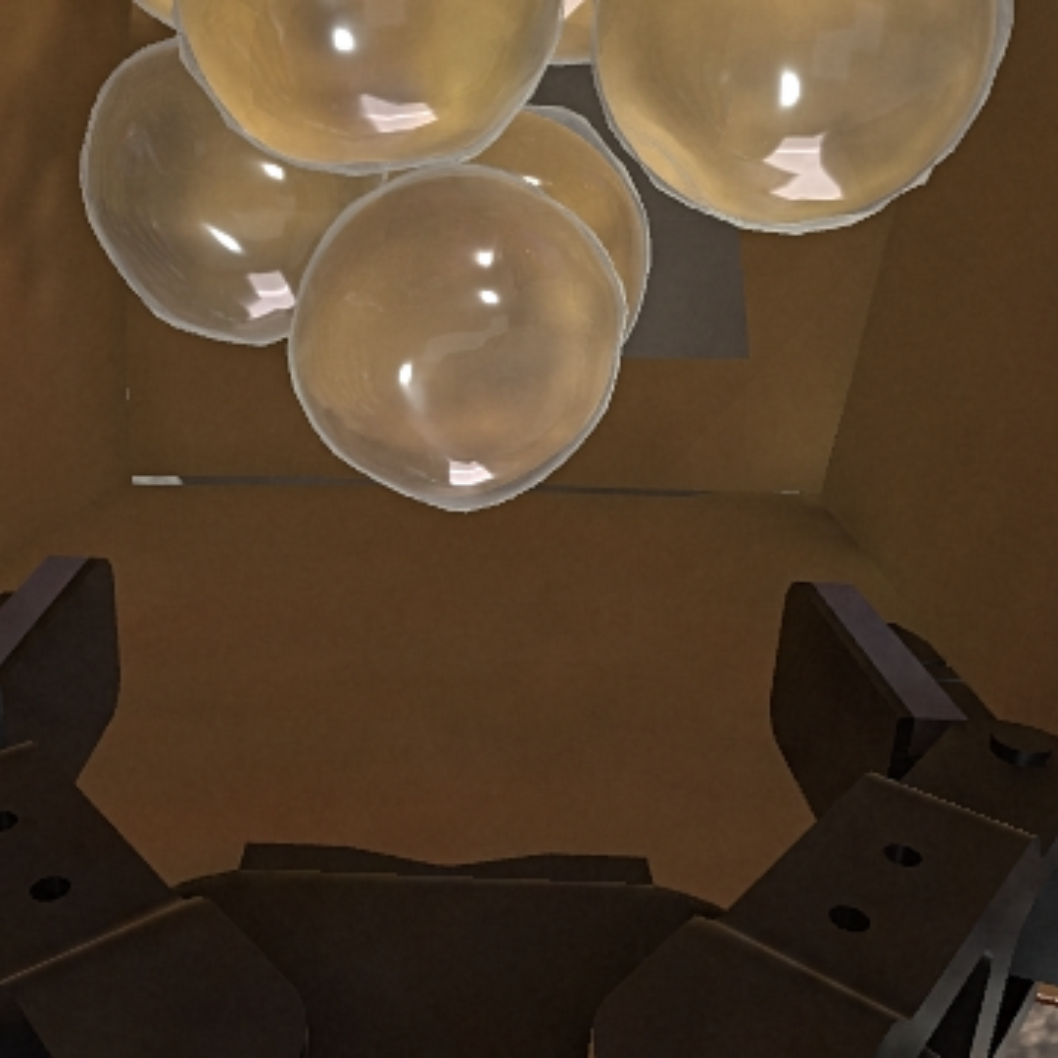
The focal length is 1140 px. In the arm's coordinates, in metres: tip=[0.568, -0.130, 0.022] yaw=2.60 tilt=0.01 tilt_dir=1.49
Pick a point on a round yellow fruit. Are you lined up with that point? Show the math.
Round yellow fruit: pixel (389, 339)
Spot straight below the gripper: (447, 421)
Offset right in the image ≈ -0.013 m
Offset up in the image ≈ 0.018 m
Image right, in the arm's axes = (cos(yaw), sin(yaw)) = (cos(2.60), sin(2.60)) = (-0.857, 0.516)
Image up, in the arm's axes = (-sin(yaw), cos(yaw)) = (-0.516, -0.857)
Move = offset right × image right + offset up × image up = -0.013 × (-0.857, 0.516) + 0.018 × (-0.516, -0.857) = (0.002, -0.022) m
Goal = tip + move = (0.568, -0.130) + (0.002, -0.022) = (0.570, -0.152) m
Length of the move = √(0.002² + (-0.022)²) = 0.022 m
Lined up (within 0.02 m)? 0.022 ≥ 0.02, so no
